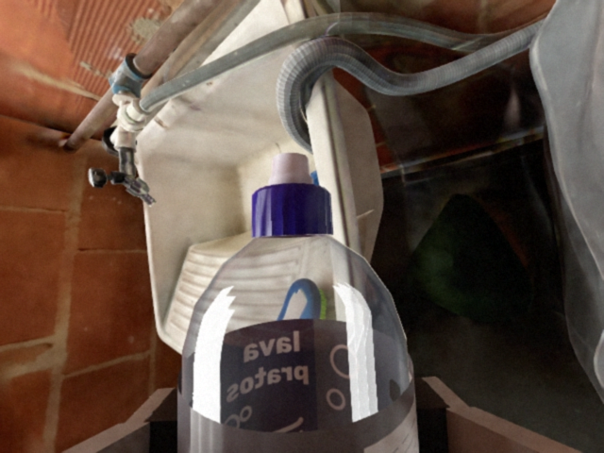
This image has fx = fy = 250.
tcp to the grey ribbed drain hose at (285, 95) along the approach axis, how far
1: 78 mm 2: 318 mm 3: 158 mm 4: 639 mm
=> 3
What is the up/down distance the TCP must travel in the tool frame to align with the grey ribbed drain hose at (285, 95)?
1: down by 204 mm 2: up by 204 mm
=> 2
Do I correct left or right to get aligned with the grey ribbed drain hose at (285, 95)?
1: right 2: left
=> 2
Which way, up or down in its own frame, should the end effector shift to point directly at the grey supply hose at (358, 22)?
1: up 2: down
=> 1
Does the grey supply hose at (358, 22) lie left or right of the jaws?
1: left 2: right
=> 2
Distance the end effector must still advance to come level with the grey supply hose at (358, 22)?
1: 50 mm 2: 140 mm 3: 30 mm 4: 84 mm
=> 2
